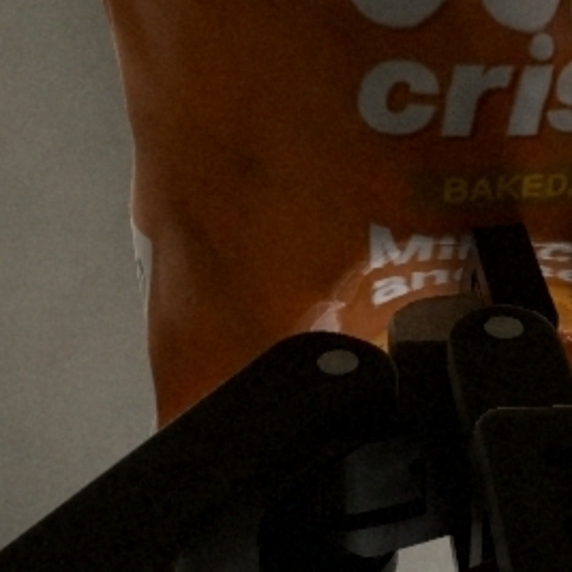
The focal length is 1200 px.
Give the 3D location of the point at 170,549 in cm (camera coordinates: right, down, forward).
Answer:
(-0.9, 2.1, 9.8)

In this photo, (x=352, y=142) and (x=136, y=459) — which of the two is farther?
(x=352, y=142)

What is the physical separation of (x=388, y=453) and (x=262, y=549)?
0.018m

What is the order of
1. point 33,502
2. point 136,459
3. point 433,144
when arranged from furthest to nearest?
point 33,502
point 433,144
point 136,459

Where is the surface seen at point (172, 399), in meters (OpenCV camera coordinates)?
(-0.017, 0.017, 0.187)

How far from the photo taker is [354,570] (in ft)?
0.420

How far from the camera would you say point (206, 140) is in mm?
170

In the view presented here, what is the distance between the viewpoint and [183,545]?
0.099 meters

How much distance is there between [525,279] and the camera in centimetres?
14.2

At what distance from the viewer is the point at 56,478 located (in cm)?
29.1

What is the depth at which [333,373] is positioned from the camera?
0.120 metres

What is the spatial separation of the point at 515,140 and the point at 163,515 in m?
0.074

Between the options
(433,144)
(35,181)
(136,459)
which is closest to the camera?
(136,459)

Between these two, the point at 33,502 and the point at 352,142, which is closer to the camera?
the point at 352,142

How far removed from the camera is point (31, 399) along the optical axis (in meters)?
0.281

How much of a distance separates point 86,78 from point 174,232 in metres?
0.079

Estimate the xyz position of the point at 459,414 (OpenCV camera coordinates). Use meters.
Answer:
(0.017, 0.013, 0.119)

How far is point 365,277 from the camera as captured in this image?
0.165 meters

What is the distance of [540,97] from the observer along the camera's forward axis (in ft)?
0.488

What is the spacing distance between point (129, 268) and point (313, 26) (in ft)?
0.404

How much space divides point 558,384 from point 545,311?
2.0 centimetres
